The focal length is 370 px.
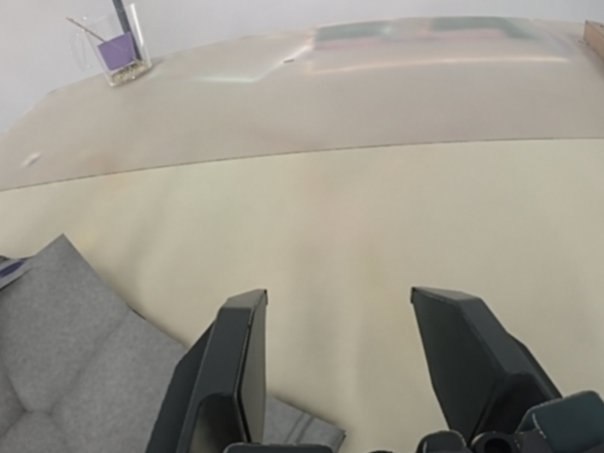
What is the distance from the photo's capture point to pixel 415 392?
0.467 ft

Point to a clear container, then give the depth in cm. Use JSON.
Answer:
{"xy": [104, 44], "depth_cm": 48.0}

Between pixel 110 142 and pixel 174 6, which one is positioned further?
pixel 174 6

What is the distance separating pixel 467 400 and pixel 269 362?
116mm

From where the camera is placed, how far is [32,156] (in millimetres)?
418

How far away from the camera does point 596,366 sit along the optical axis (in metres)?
0.12

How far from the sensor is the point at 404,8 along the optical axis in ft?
2.17

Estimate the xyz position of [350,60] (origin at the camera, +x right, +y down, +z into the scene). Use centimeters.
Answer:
(5.9, -20.1, 40.8)

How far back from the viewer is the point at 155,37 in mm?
743

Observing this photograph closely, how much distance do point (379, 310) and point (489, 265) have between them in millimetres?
66

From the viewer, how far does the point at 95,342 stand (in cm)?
17.1

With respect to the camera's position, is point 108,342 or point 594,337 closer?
point 594,337

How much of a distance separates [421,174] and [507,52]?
0.929 feet

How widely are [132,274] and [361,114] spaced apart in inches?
8.98

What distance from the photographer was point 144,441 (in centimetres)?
13.3

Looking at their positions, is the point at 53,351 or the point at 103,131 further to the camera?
the point at 103,131

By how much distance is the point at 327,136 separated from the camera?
293 millimetres

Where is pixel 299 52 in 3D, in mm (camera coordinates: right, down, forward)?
(-4, -236, 460)
